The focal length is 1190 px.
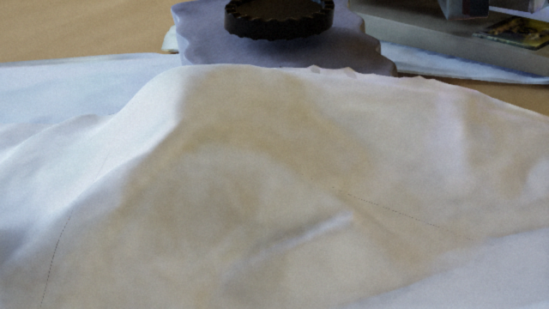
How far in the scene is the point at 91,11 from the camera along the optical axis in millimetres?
458

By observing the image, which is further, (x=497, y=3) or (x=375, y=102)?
(x=497, y=3)

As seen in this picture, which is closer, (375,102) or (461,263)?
(461,263)

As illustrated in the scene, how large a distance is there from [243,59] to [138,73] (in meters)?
0.053

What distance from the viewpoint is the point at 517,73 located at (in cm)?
37.1

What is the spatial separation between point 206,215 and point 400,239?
43 millimetres

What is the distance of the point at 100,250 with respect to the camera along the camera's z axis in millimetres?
236

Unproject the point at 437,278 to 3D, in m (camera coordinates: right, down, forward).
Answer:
(0.035, 0.026, 0.254)

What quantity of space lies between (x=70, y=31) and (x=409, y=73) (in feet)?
0.430

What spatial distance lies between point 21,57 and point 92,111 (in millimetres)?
75

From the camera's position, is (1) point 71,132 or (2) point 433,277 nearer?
(2) point 433,277

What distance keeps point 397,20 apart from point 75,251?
192mm

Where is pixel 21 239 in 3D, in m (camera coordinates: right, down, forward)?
(-0.054, 0.018, 0.256)

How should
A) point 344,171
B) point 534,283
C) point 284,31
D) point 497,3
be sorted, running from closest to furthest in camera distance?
point 534,283
point 344,171
point 284,31
point 497,3

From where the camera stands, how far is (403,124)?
29.2cm

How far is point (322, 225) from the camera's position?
0.259m

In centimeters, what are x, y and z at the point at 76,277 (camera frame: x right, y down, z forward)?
(-3.9, 2.4, 23.3)

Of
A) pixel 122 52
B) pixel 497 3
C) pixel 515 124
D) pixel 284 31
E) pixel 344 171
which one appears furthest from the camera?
pixel 122 52

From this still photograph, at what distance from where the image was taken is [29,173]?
0.940ft

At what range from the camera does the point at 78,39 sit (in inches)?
16.73

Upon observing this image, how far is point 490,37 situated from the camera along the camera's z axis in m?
0.377

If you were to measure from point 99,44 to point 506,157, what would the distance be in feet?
0.591

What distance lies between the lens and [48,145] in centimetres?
29.6
